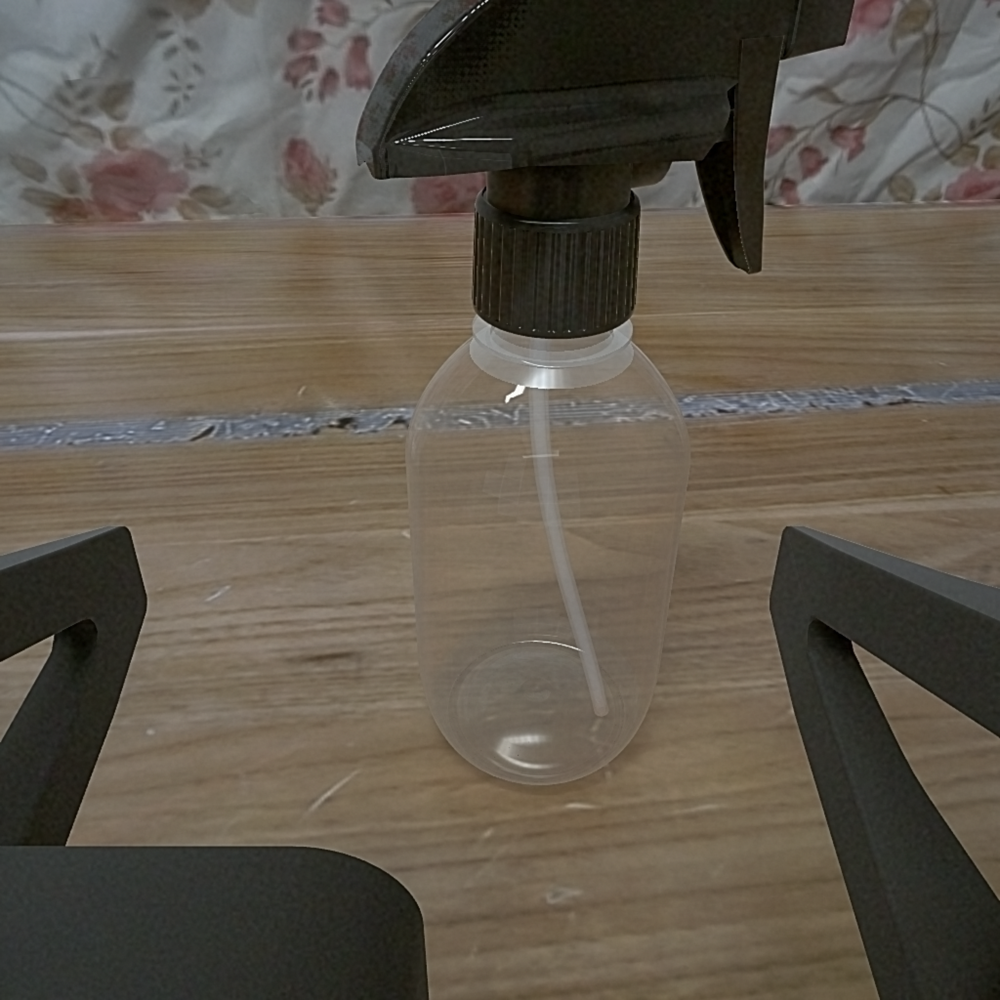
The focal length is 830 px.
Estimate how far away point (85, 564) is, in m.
0.105
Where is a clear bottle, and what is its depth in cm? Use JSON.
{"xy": [588, 511], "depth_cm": 15.8}
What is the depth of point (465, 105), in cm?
12.8
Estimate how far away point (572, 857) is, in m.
0.202
